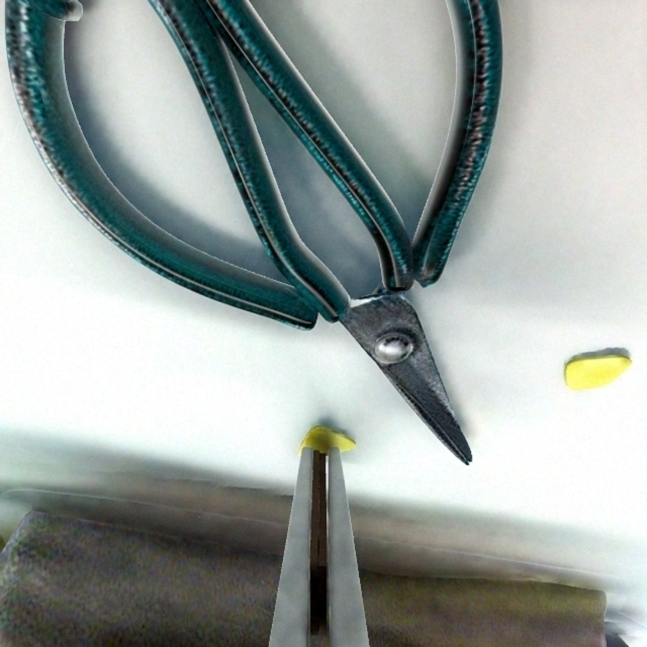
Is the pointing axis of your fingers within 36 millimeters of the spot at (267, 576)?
nope
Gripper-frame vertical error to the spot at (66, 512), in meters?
0.032 meters down
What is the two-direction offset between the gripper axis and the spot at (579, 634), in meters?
0.124 meters to the right / 0.109 meters down
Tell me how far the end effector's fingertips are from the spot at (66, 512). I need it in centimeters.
11.3 centimeters
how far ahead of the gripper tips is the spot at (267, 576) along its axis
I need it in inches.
0.6 inches
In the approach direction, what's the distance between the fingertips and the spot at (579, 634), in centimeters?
2.2 centimeters
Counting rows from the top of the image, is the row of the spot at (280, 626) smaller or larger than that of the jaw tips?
larger
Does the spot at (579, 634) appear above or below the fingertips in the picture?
below
